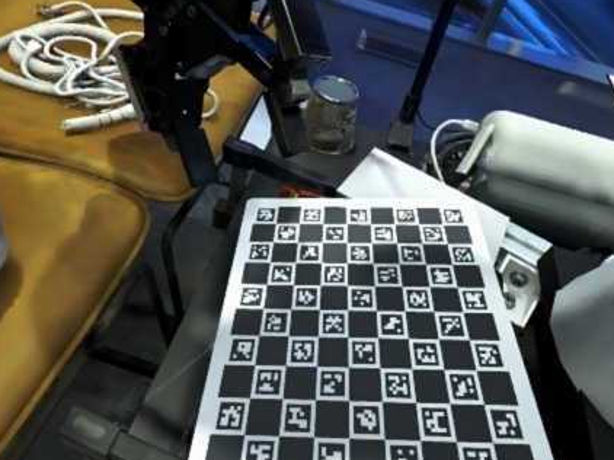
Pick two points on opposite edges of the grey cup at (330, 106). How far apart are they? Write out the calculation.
True size ≈ 9.2 cm
Endpoints: (325, 154), (334, 76)
Size in pixels = √((334 - 325)² + (154 - 76)²) = 79 px
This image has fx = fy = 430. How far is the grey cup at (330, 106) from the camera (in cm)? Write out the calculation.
Distance = focal length × true size / size in pixels = 430 × 9.2 / 79 = 50.1 cm
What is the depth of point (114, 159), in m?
0.43
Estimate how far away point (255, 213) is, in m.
0.37
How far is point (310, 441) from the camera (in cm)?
24.2
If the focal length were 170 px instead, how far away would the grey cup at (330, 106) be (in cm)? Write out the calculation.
Distance = focal length × true size / size in pixels = 170 × 9.2 / 79 = 19.8 cm
